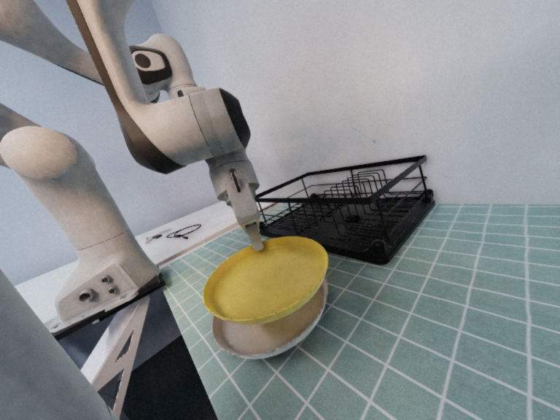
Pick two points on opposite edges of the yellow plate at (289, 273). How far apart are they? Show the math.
Real size ~ 18.1 cm
Opposite edges: (205, 307), (327, 255)
Apparent size = sqrt((327 - 205)**2 + (307 - 255)**2) = 133 px
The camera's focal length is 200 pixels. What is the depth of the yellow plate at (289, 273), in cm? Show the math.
Depth = focal length * real size / apparent size = 200 * 18.1 / 133 = 27.2 cm
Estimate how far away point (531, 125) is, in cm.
37.1
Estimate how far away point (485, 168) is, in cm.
43.7
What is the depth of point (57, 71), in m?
1.011
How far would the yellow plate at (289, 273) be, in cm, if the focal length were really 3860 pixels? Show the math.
Depth = focal length * real size / apparent size = 3860 * 18.1 / 133 = 525.3 cm
